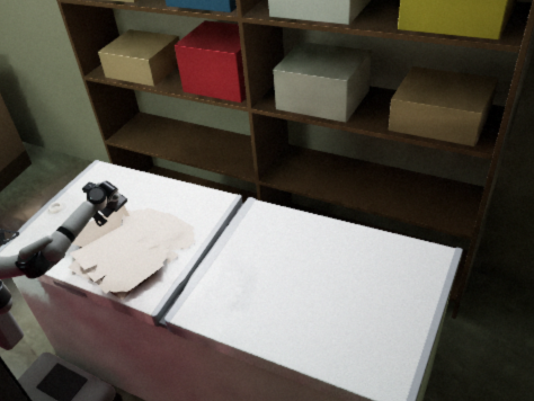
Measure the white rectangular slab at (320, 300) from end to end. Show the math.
Actual size ~ 85.8 cm
Edges: (200, 263), (436, 337)
Size in pixels = sqrt((436 - 200)**2 + (337 - 263)**2) = 247 px
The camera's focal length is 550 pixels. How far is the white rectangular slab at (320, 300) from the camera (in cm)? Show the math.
Distance from the camera = focal length * actual size / size in pixels = 550 * 85.8 / 247 = 191.1 cm
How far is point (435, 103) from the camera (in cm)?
210.3
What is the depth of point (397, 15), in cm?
206.3
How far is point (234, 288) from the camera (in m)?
1.97
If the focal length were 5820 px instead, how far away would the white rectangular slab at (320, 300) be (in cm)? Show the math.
Distance from the camera = focal length * actual size / size in pixels = 5820 * 85.8 / 247 = 2021.7 cm
